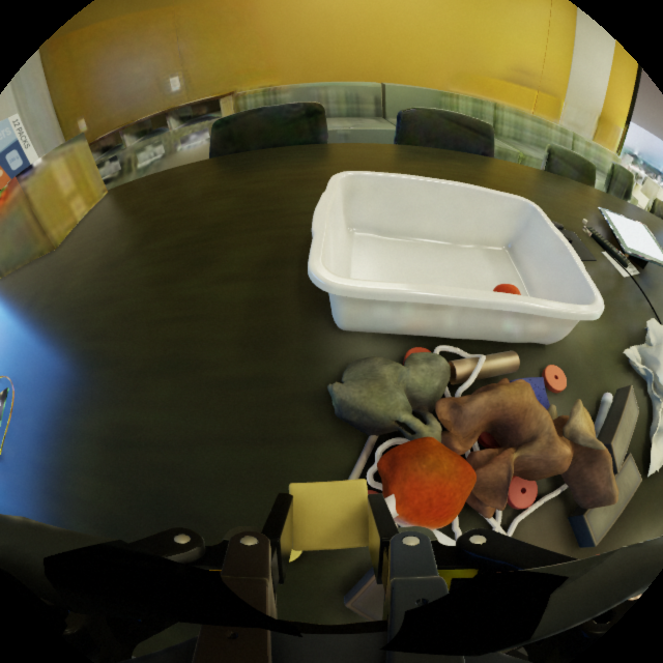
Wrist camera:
### For alignment with the dark grey block at (622,429), is a left correction of the hand required? Write 1 for yes and 0 for no.
0

### What is the depth gap between the gripper fingertips and the dark grey block at (622,429), along the approach direction only? Use mm. Tell me briefly.
90 mm from the fingertips.

